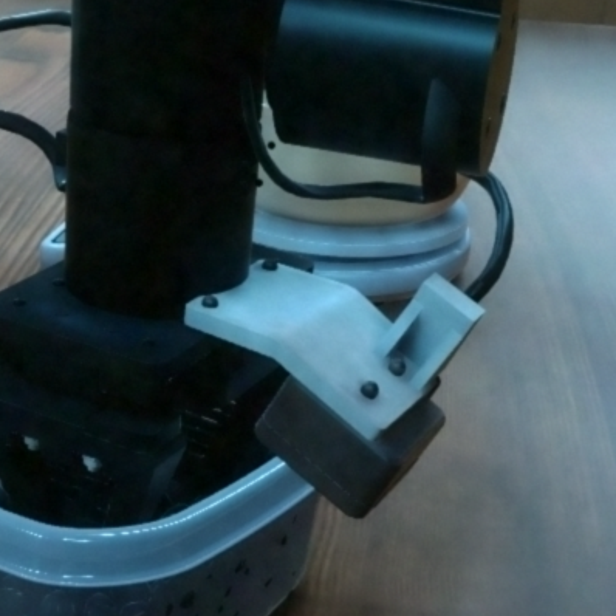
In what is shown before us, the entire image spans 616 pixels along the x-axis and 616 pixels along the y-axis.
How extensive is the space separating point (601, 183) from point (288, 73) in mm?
659

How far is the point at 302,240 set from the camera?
77.4 cm

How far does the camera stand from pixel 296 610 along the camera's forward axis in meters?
0.528

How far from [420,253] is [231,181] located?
37.2 cm

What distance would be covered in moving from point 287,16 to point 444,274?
0.409 meters

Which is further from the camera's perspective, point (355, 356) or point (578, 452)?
point (578, 452)

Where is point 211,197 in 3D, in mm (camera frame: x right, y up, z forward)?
(-28, 32, 436)

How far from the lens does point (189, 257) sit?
0.441 metres

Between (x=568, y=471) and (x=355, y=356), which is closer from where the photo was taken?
(x=355, y=356)

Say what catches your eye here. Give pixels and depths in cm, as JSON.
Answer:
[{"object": "clear plastic container", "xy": [14, 559], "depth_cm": 42.1}]

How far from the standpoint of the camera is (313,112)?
410 mm

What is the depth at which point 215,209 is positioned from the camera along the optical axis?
0.439 m

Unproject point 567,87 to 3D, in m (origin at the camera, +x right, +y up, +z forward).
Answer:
(0.221, 0.188, 1.292)

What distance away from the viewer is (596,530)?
23.36 inches

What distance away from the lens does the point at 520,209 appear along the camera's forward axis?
3.167 ft

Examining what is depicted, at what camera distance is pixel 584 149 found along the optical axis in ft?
3.641

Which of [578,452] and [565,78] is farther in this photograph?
[565,78]

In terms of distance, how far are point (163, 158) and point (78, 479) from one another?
0.105 meters
